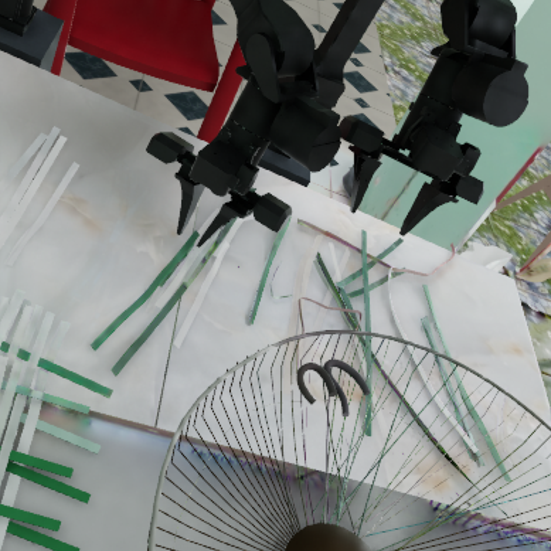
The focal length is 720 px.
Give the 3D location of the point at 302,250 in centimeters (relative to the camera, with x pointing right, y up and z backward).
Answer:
(4.0, 3.7, -109.0)

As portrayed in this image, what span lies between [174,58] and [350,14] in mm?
830

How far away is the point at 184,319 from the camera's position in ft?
2.89

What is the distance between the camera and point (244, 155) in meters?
0.85

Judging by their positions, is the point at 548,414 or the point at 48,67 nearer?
the point at 548,414

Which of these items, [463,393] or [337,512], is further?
[463,393]

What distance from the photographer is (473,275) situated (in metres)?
1.27

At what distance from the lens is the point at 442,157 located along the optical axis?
0.81 m

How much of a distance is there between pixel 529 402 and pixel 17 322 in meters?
0.78

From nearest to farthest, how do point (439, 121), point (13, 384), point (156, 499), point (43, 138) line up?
1. point (156, 499)
2. point (13, 384)
3. point (439, 121)
4. point (43, 138)

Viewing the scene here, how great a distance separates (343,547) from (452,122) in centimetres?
50.3

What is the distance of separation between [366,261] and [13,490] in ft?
2.34

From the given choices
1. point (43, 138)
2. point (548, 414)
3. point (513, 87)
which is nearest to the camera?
point (513, 87)

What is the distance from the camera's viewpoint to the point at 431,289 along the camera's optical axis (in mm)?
1179

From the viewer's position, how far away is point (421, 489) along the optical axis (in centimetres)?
86.8

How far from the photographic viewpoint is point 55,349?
2.047 feet

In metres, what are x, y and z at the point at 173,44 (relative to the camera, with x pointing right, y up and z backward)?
(-0.256, 0.573, -1.861)

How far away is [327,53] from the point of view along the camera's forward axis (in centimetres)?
112.1

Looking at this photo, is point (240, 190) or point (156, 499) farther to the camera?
point (240, 190)

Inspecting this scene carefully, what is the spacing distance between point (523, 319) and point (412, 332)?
0.28 m

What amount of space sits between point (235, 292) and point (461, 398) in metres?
0.36

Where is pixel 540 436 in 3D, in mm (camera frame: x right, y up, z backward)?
(387, -236, -1048)

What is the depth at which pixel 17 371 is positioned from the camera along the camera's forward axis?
583 millimetres
